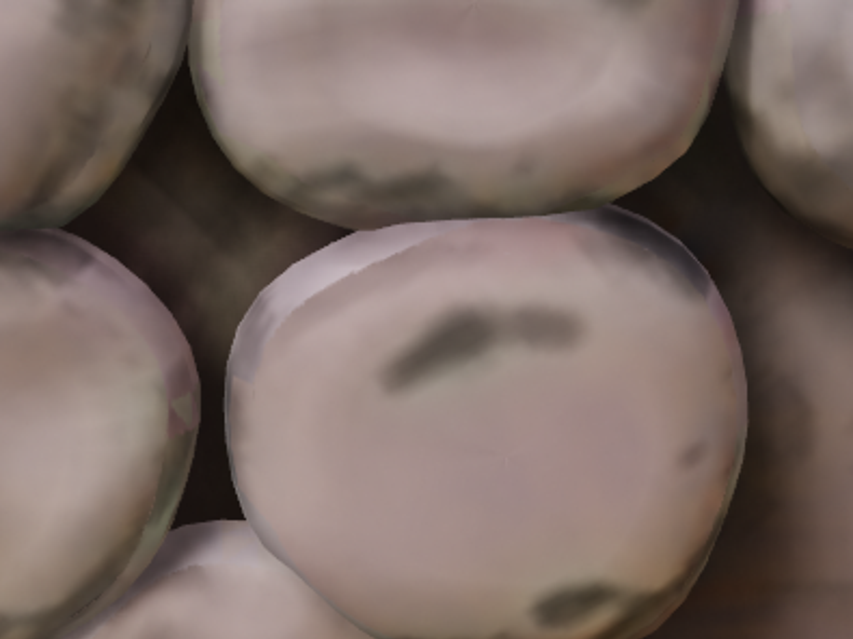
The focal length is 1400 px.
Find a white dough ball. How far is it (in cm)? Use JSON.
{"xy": [458, 450], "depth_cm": 8.6}
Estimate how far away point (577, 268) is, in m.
0.084
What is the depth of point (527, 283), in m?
0.083
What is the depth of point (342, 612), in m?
0.091
